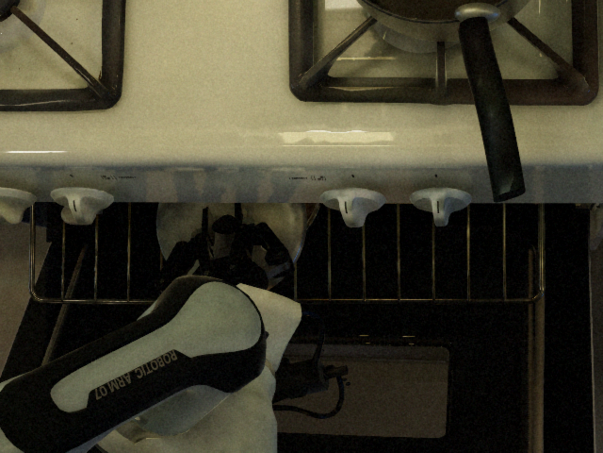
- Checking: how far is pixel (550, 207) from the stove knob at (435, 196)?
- Approx. 0.57 m.
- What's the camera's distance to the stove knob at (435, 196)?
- Approx. 1.13 m.
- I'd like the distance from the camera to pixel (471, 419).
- Approx. 1.43 m.
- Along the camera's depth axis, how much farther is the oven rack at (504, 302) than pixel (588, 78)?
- Approx. 0.32 m.
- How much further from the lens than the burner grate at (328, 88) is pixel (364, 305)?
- Approx. 0.46 m.
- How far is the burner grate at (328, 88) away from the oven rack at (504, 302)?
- Approx. 0.40 m.
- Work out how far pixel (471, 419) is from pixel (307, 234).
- Approx. 0.36 m.
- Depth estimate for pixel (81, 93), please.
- Approx. 1.15 m.
